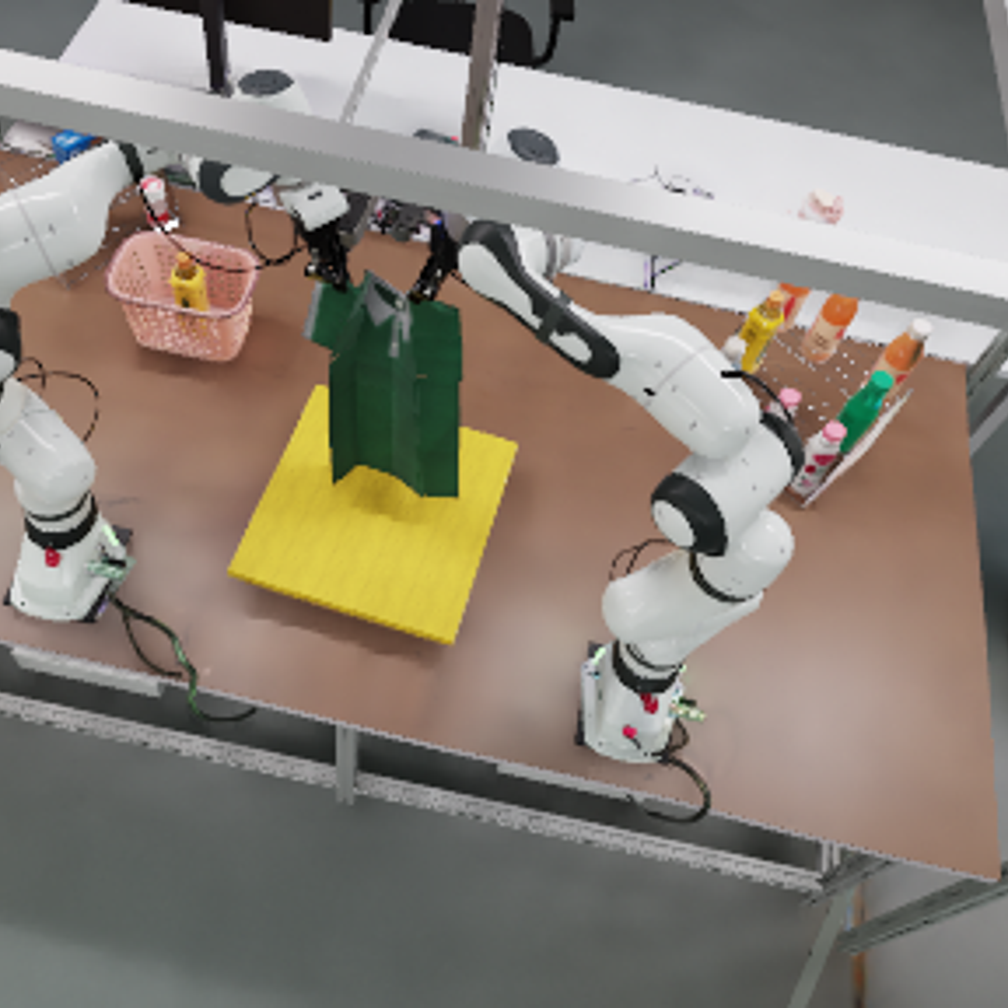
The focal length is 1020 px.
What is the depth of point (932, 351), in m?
2.391
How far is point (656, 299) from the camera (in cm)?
239.7
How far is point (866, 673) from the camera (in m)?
1.921
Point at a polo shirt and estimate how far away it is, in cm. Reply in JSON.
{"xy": [379, 425], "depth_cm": 186.2}
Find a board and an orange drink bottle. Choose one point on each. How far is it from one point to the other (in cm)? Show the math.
Board: pixel (344, 568), depth ≈ 186.1 cm
Orange drink bottle: pixel (817, 337), depth ≈ 204.2 cm
Gap across the image ≈ 103.1 cm
Depth gap = 204.2 − 186.1 = 18.1 cm
Distance = √(gap across the image² + depth gap²) = √(103.1² + 18.1²) = 104.7 cm
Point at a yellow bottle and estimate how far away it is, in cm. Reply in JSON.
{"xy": [757, 334], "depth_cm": 205.7}
